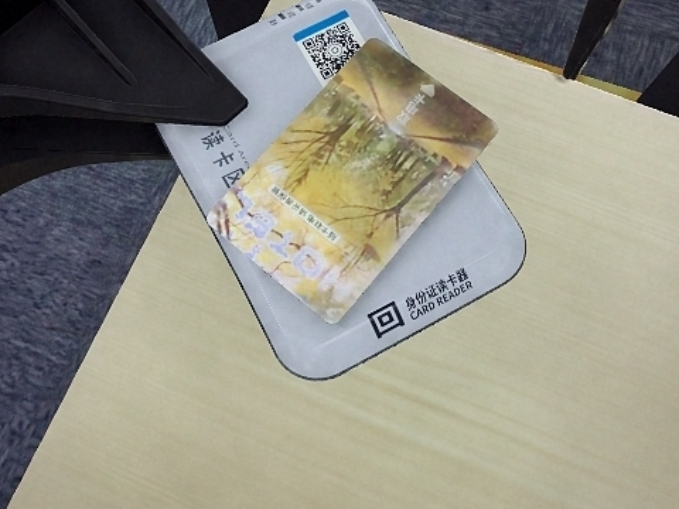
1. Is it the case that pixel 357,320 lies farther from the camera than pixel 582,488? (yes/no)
No.
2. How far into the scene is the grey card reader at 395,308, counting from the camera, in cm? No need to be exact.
Approximately 21 centimetres.
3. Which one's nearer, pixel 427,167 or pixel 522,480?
Pixel 427,167.
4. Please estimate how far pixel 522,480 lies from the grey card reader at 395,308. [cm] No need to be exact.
About 17 centimetres.
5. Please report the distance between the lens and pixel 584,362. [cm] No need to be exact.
The camera is 35 centimetres from pixel 584,362.
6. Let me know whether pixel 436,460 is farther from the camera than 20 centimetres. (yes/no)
Yes.
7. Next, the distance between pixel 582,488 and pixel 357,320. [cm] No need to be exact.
I'd say 19 centimetres.
